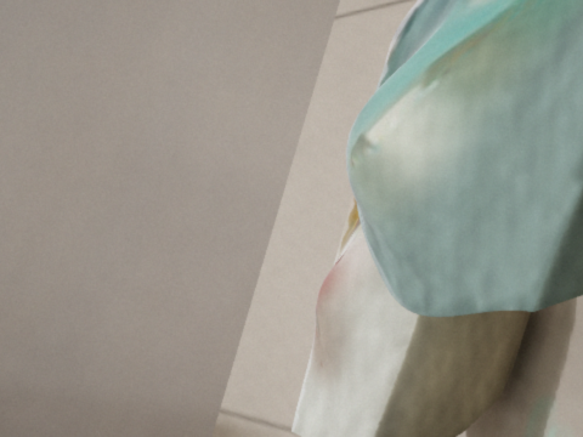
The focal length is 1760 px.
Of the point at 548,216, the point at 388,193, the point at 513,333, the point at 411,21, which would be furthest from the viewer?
the point at 513,333

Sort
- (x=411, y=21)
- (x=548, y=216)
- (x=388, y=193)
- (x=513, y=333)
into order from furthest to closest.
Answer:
(x=513, y=333) → (x=411, y=21) → (x=388, y=193) → (x=548, y=216)

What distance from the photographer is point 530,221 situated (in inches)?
42.21

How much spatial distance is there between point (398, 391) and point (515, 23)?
31.0cm

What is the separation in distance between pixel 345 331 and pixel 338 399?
0.054 meters

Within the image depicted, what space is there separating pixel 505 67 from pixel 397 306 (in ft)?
0.856

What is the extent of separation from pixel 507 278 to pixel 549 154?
3.15 inches

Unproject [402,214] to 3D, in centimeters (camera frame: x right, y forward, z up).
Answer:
(7.2, 114.5, 0.3)

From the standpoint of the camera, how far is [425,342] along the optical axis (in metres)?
1.315

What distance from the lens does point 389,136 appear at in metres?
1.141

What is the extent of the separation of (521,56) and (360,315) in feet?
0.951

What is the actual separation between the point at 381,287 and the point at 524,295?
27.8 centimetres

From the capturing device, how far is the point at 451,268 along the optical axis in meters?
1.121

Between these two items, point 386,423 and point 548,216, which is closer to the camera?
point 548,216

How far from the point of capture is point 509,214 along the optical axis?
3.564 feet

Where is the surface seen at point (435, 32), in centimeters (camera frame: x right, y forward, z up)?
(9.8, 120.1, 12.7)

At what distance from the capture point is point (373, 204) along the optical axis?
3.805ft

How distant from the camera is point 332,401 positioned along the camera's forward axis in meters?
1.355

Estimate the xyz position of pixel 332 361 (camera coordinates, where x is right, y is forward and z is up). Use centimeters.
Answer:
(3.1, 135.0, -10.9)

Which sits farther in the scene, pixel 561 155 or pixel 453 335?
pixel 453 335

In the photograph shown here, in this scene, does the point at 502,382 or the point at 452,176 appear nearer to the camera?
the point at 452,176

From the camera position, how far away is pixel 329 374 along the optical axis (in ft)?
4.450

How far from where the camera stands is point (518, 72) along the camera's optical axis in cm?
111.8
